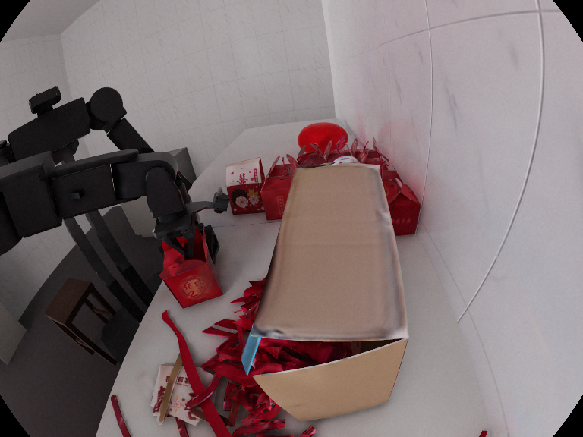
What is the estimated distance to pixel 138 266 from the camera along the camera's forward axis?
66.51 inches

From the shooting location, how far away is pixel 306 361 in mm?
206

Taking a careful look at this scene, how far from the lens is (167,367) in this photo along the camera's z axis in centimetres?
30.8

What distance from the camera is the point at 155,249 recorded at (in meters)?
1.861

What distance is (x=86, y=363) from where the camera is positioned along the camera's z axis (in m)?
0.904

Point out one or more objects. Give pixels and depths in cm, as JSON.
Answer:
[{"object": "red gift box", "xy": [183, 278], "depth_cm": 39.2}, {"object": "dark red strap", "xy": [118, 415], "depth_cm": 21.8}, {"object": "white printed card", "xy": [183, 397], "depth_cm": 26.0}, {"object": "red ribbon", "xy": [233, 376], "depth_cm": 27.5}, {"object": "red strip", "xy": [193, 380], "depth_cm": 28.3}, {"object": "brown cardboard carton", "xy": [314, 259], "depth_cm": 20.9}]

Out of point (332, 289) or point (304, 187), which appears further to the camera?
point (304, 187)

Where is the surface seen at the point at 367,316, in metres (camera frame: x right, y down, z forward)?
(0.054, 0.071, 0.153)

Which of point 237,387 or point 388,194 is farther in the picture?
point 388,194

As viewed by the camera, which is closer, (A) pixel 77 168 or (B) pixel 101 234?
(A) pixel 77 168

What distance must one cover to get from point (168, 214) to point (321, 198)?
0.247m

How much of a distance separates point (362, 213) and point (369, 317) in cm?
13.4

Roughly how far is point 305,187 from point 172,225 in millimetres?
222

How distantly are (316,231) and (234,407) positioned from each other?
0.274 metres

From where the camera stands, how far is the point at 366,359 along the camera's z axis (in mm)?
140

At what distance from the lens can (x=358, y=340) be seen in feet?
0.455

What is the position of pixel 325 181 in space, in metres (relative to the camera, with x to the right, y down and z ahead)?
(0.048, -0.052, 0.329)

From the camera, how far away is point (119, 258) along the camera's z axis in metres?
0.743
